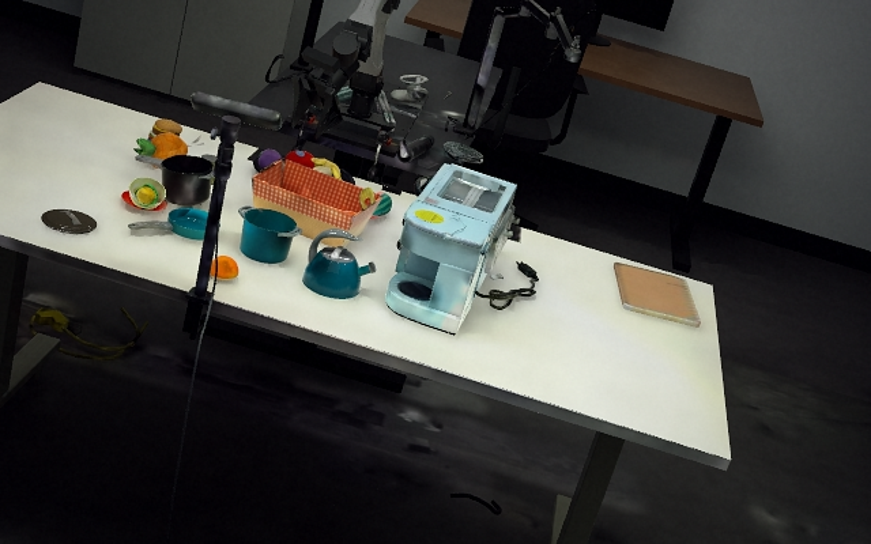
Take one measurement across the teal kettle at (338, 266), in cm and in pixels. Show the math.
Physical size ≈ 11.9 cm
Edges: (309, 252), (360, 276)
Size in the image = √((360 − 309)² + (276 − 252)²) = 56 px
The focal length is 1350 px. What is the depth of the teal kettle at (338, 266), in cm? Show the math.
Distance = focal length × physical size ÷ size in the image = 1350 × 11.9 ÷ 56 = 286.9 cm
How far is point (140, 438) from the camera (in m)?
3.541
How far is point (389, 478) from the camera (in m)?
3.679
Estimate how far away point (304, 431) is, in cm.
378.0
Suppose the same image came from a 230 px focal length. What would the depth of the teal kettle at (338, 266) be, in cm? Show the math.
Distance = focal length × physical size ÷ size in the image = 230 × 11.9 ÷ 56 = 48.9 cm
